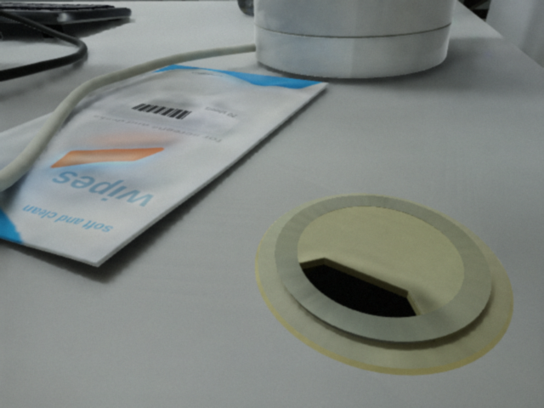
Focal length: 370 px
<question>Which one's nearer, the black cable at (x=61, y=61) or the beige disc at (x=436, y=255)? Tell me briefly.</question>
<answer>Looks like the beige disc.</answer>
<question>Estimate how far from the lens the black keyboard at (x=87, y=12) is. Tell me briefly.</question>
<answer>The black keyboard at (x=87, y=12) sits about 43.8 cm away.</answer>
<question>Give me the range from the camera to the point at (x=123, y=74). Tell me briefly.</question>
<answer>Around 24.8 cm.</answer>
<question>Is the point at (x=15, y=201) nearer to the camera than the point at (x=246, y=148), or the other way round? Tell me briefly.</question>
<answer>I'd say the point at (x=15, y=201).</answer>
